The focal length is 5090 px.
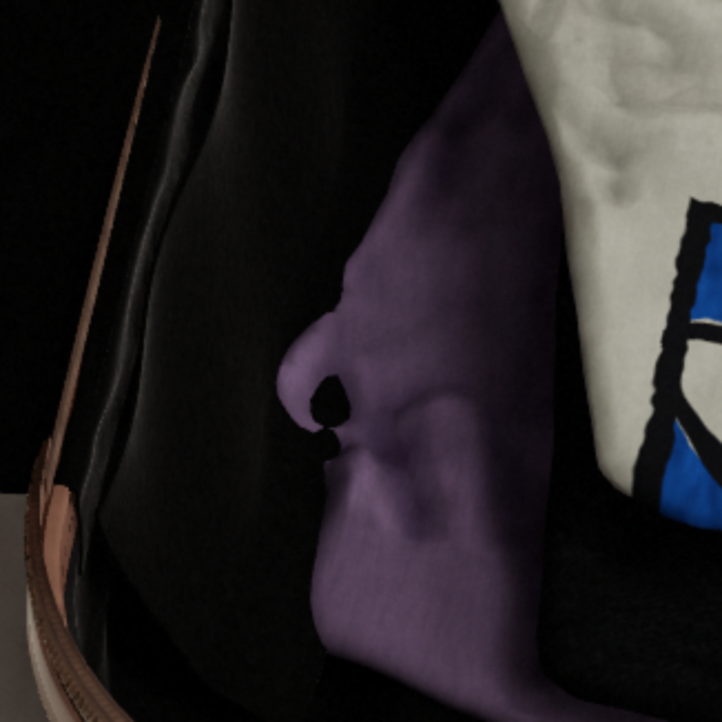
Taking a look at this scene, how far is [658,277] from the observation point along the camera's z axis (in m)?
1.083

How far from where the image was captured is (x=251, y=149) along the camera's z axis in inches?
44.29

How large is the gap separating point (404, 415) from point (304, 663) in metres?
0.068

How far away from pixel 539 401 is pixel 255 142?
86mm

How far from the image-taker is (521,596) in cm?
110.6

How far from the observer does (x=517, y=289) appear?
45.50 inches

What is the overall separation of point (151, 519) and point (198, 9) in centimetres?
11.3

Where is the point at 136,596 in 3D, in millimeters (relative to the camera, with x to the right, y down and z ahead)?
(-48, 51, 1097)

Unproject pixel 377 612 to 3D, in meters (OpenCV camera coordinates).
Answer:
(0.004, 0.055, 1.103)

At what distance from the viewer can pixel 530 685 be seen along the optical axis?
109.6 cm

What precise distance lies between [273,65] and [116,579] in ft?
0.420

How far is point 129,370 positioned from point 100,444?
0.092 ft

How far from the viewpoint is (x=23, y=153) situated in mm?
1071

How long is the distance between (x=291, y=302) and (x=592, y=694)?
12.1 cm

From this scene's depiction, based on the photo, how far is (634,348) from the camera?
107.3 cm

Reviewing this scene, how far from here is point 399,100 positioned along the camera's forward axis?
1185 millimetres

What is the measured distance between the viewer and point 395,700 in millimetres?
1103

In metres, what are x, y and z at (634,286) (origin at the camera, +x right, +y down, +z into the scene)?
(0.058, -0.016, 1.081)
